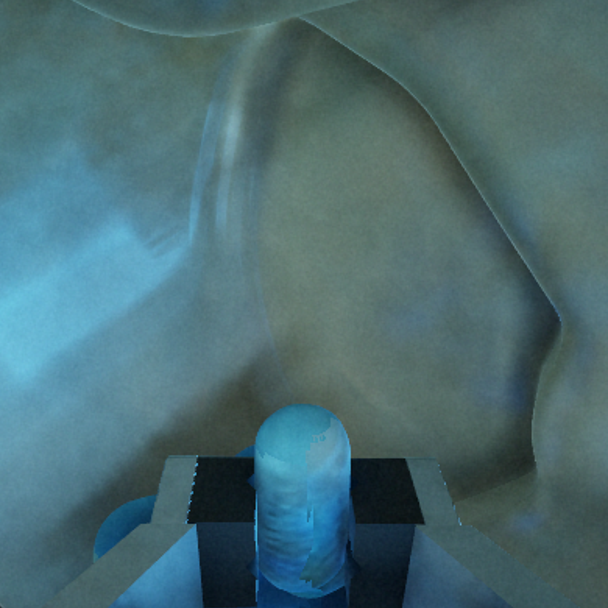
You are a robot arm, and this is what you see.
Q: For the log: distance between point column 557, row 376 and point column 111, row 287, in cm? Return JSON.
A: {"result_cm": 8}
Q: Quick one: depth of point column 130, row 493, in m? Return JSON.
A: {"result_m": 0.13}
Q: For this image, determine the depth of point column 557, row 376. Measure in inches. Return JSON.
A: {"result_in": 4}
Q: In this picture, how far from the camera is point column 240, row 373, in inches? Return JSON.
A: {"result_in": 6}
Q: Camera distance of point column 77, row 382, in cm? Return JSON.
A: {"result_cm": 12}
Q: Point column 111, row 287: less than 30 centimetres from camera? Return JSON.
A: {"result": true}
